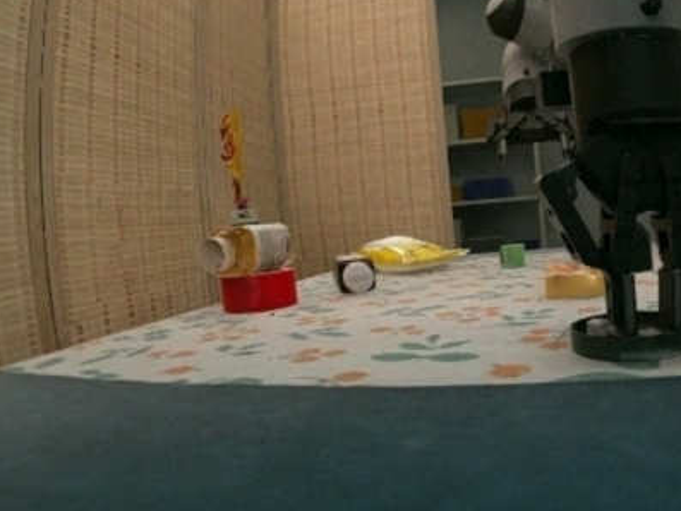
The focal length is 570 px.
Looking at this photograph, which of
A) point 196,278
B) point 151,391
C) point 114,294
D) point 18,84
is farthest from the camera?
point 196,278

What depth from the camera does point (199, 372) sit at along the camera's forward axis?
397 millimetres

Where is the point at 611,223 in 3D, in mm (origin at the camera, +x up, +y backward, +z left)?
(19, -297, -153)

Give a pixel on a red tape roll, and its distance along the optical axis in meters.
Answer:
(263, 287), 0.693 meters

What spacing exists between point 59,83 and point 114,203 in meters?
0.207

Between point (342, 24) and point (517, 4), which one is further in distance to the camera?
point (342, 24)

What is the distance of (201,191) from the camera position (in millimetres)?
1124

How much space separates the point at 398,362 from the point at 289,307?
1.163 feet

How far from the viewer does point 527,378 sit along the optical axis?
0.292 meters

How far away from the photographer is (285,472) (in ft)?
0.698

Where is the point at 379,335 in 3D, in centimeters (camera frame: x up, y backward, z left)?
(-6.6, -46.7, -3.2)

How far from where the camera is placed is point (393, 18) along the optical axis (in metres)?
1.506

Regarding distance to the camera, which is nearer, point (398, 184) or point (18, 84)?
point (18, 84)

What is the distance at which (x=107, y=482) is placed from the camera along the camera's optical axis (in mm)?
213

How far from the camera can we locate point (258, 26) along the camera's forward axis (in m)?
1.506

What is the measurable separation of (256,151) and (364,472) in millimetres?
1328

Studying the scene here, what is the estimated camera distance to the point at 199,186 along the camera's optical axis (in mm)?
1123

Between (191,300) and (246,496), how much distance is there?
89.8 cm
